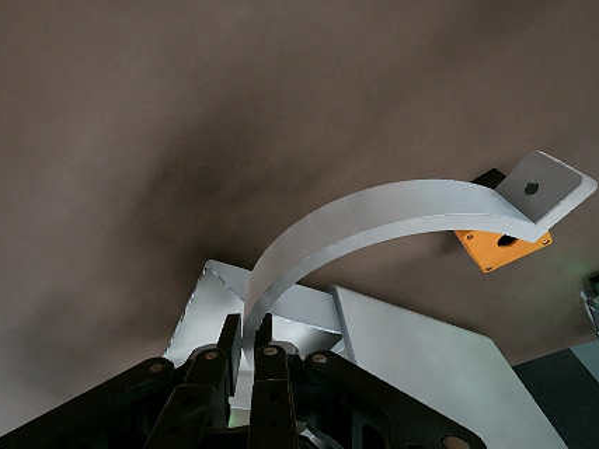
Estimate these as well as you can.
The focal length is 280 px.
Who's closer to the camera, the point at (256, 86) or the point at (560, 176)?
the point at (560, 176)

Estimate the distance from the camera to the white curved bracket located at (526, 192). Answer in centimeters. Round it.
11 cm

Tell me which of the point at (9, 289) and the point at (263, 387) sits nearer to the lens.
the point at (263, 387)

which is nearer, the point at (206, 254) or the point at (190, 184)
the point at (190, 184)

How far back from the lens is the point at (118, 201) (centimeters)? Round it.
31 cm

What's the straight distance from the point at (9, 289) over to the white curved bracket located at (526, 192) (centimeters)? Round it.
58 cm

